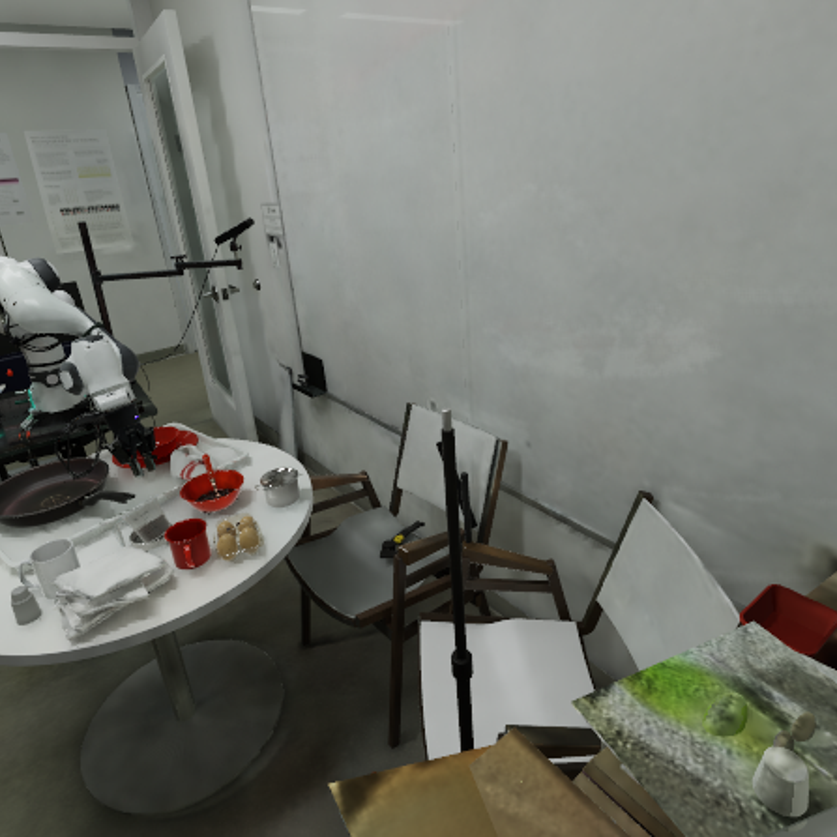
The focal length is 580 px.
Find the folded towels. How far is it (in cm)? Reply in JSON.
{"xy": [90, 583], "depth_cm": 115.1}
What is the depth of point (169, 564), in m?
1.312
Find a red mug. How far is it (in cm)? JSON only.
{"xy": [188, 543], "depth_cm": 126.2}
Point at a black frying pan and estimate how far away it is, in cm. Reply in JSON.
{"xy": [29, 506], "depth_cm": 159.4}
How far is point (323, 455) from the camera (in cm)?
296.7
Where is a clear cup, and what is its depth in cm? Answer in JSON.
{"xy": [150, 519], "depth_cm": 135.8}
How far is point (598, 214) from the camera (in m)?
1.281
